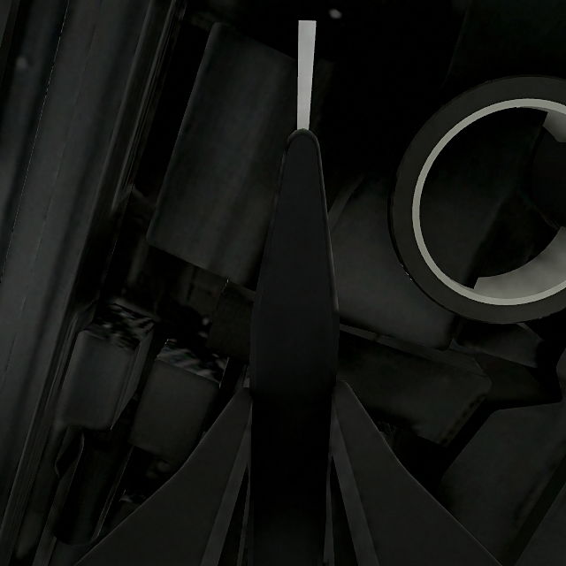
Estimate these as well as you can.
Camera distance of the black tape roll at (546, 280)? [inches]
4.7
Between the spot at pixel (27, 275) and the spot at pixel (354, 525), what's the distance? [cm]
8.6
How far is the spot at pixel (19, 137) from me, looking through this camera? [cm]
10.9
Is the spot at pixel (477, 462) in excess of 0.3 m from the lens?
no
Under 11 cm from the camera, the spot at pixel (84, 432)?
no
